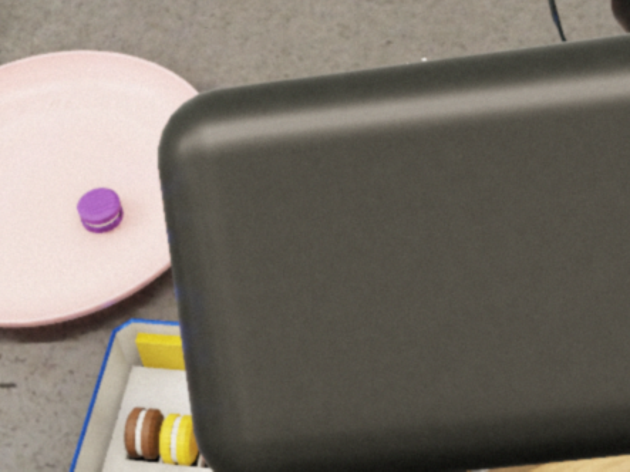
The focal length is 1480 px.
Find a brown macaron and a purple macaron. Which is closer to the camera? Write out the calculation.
Brown macaron: pixel (145, 437), depth: about 81.3 cm
Purple macaron: pixel (94, 204), depth: about 94.4 cm
Depths: 81.3 < 94.4
Closer: brown macaron
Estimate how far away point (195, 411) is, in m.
0.38
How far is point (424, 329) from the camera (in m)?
0.36
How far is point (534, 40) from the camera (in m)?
1.01
